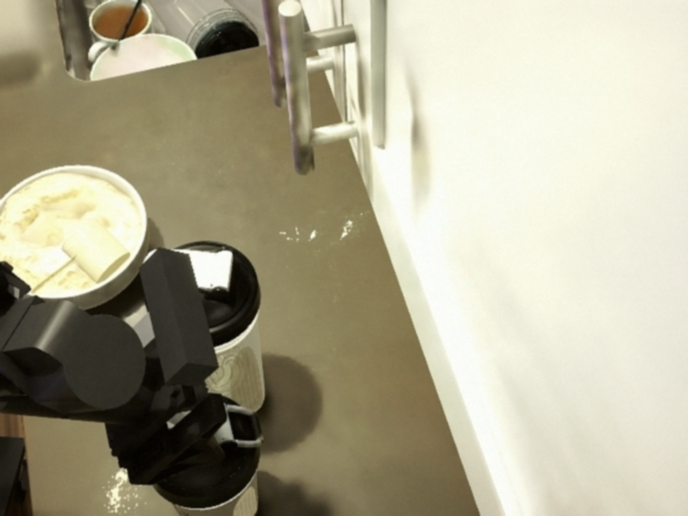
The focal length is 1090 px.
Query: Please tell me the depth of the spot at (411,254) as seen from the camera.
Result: 21.8 in.
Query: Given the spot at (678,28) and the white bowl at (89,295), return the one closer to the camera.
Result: The spot at (678,28).
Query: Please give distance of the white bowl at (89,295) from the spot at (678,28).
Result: 35.3 in.
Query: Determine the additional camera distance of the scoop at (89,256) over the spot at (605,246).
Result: 30.2 in.
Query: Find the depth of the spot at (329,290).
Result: 44.5 in.
